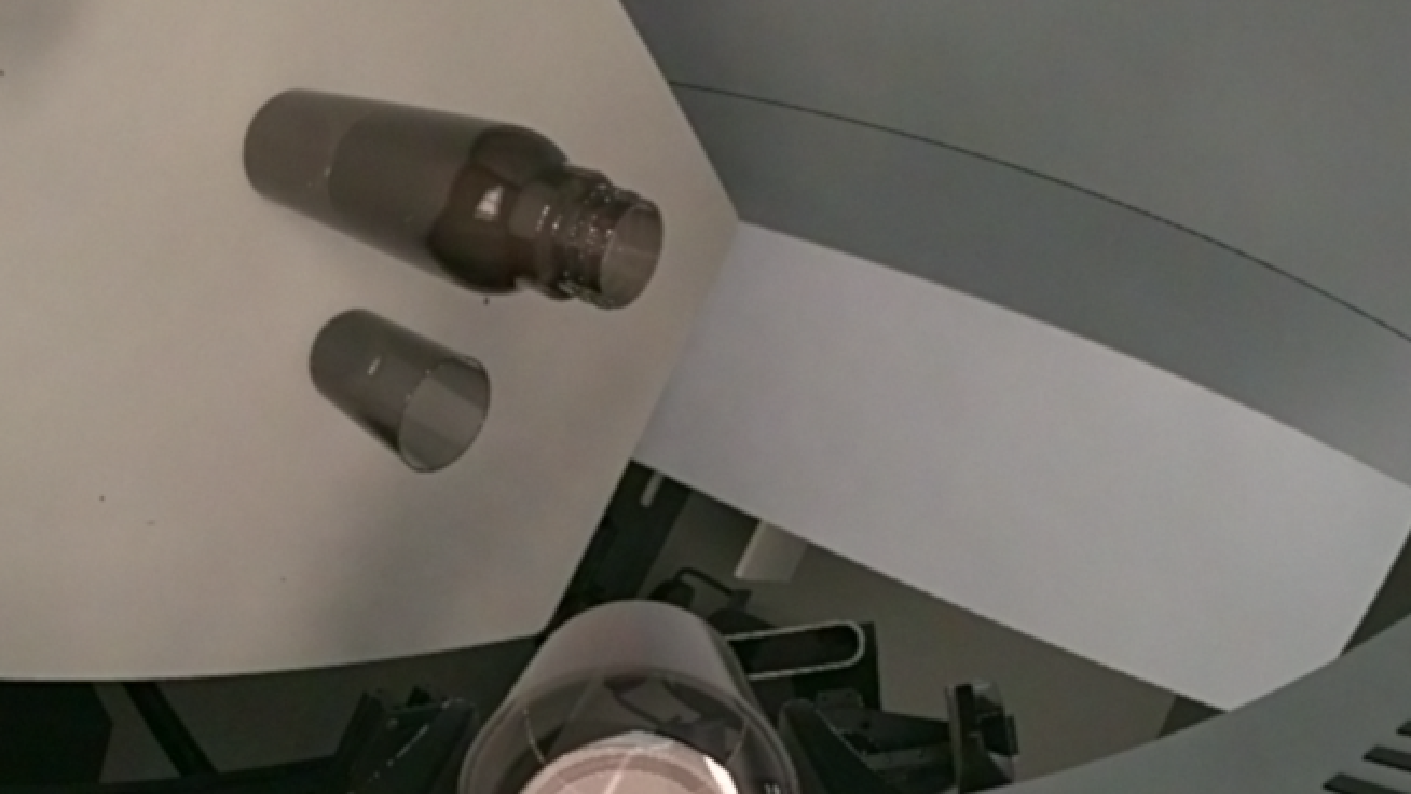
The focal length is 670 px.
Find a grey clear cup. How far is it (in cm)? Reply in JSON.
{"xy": [400, 365], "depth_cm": 34.0}
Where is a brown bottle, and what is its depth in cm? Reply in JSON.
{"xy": [376, 154], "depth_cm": 23.5}
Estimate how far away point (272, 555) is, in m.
0.404
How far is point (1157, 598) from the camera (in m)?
0.681
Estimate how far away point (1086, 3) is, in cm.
39.6
